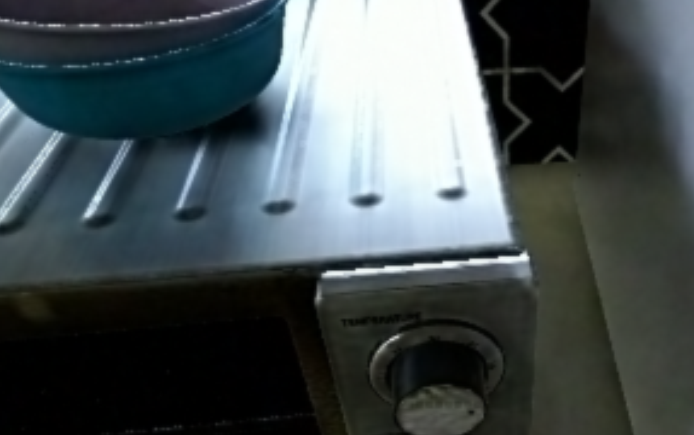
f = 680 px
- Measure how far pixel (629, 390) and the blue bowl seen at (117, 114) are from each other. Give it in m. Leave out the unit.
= 0.323
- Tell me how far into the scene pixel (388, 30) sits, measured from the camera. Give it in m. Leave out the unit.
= 0.345
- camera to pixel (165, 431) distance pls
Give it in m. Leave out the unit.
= 0.384
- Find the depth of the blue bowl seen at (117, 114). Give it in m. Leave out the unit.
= 0.256
